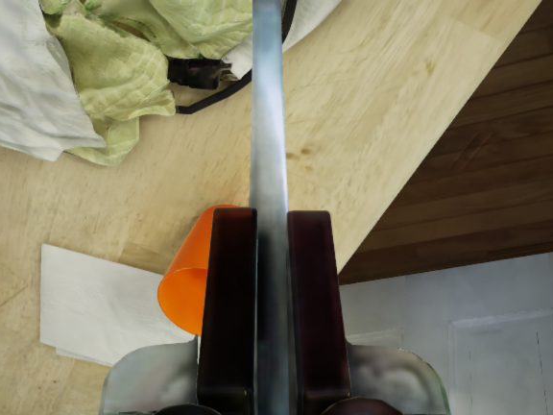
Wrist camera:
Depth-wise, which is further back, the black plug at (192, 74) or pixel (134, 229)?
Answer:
pixel (134, 229)
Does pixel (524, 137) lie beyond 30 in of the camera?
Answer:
Yes.
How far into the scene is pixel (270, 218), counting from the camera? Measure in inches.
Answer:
5
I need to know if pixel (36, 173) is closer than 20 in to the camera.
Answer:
No.
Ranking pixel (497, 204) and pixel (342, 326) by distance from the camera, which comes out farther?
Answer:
pixel (497, 204)
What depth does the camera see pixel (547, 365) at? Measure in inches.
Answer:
61
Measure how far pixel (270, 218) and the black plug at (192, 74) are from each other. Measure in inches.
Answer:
16
